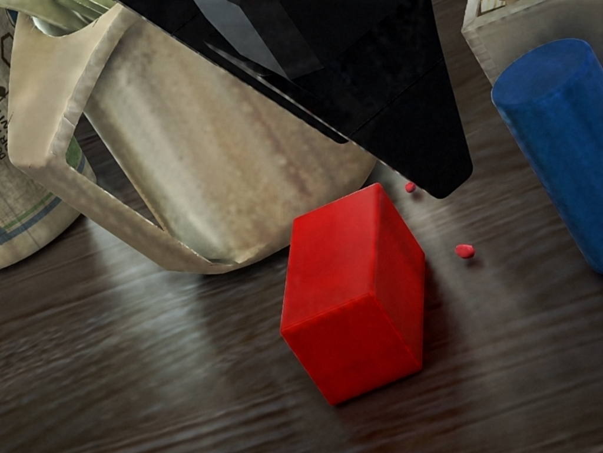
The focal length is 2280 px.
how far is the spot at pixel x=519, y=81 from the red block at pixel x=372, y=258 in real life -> 6.8 centimetres
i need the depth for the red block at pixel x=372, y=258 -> 63.6 centimetres
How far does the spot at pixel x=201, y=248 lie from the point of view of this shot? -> 73.2 centimetres
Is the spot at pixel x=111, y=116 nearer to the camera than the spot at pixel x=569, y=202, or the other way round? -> the spot at pixel x=569, y=202
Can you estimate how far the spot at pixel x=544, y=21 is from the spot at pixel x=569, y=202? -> 5.8 centimetres
